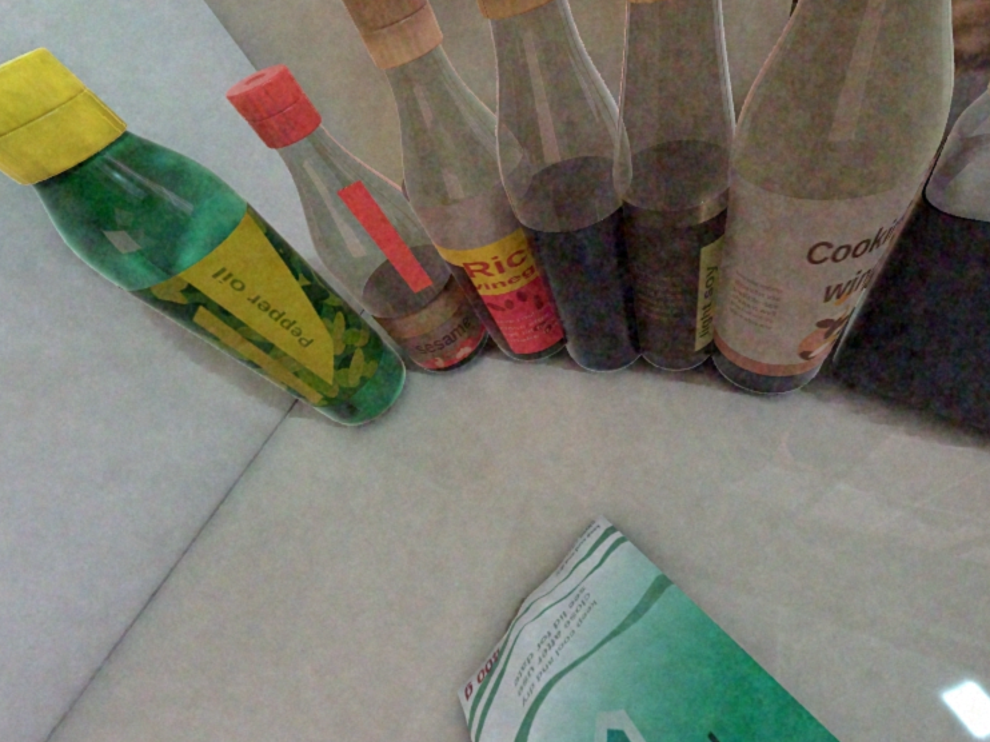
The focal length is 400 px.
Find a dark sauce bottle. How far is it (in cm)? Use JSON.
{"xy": [575, 111], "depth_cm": 15.4}
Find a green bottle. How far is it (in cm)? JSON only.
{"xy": [119, 220], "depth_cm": 17.2}
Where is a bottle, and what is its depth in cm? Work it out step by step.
Position in the image: (838, 138)
Endpoints: (747, 97), (923, 180)
Apparent size = sqrt((923 - 747)^2 + (180 - 97)^2) = 195 px
Real size ≈ 6.4 cm
Distance = focal length * real size / apparent size = 400 * 6.4 / 195 = 13.1 cm
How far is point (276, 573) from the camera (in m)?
0.27
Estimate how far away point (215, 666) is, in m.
0.24
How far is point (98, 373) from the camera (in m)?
0.24
